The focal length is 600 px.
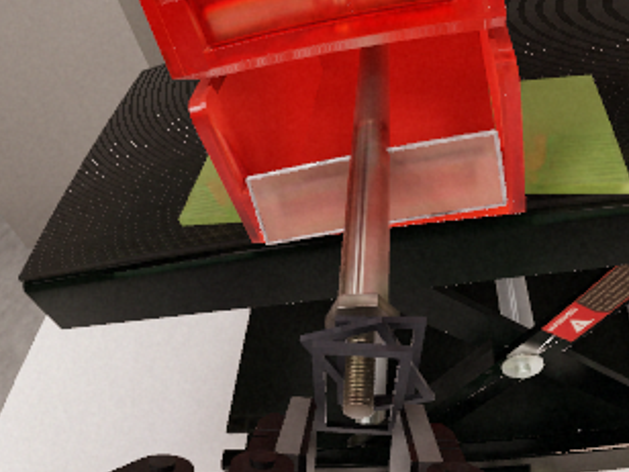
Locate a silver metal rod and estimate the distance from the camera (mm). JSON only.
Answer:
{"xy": [368, 154], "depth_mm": 186}

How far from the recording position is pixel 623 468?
390 mm

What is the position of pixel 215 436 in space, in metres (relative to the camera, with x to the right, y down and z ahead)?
(-0.092, 0.180, 0.519)

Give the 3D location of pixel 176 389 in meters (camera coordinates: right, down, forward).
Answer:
(-0.138, 0.149, 0.570)

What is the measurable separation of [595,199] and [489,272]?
0.197 feet

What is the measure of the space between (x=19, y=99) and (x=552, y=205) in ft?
5.64

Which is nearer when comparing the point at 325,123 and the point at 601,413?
the point at 325,123

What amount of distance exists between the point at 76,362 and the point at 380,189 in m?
0.57

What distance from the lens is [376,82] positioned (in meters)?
0.22

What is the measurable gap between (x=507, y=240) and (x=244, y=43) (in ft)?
0.45

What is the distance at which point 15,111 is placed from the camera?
64.31 inches

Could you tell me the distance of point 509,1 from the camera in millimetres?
368

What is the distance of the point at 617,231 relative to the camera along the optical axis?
0.754ft

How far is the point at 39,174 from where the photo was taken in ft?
5.97

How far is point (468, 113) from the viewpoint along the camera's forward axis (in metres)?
0.28

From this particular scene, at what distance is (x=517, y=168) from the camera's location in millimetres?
193

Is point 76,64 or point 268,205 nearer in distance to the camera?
point 268,205
